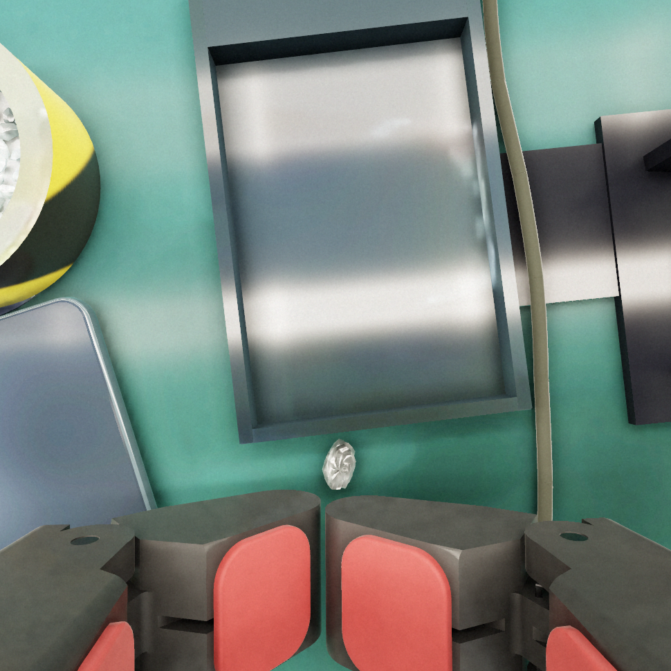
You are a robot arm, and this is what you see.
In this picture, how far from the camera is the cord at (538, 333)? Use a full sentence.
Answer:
The cord at (538, 333) appears at a camera distance of 18.9 cm.
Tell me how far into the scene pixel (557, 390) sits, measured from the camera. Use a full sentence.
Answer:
The camera's distance to pixel (557, 390) comes out to 19.6 cm.
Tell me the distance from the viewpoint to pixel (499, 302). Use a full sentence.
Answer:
From where the picture was taken, pixel (499, 302) is about 18.6 cm away.
